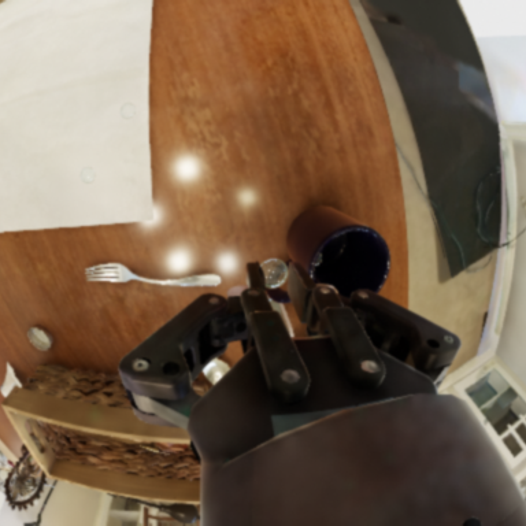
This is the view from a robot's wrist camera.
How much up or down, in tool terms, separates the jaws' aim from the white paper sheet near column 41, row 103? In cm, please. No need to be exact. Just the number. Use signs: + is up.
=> +16
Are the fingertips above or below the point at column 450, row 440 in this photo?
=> above
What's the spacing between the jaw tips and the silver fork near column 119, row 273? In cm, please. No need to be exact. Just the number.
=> 22
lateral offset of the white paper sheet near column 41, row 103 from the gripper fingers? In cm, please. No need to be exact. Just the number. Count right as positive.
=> -25
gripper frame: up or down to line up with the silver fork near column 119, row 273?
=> down
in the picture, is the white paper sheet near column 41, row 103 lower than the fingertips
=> no
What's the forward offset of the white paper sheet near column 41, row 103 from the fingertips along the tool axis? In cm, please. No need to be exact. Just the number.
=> 15
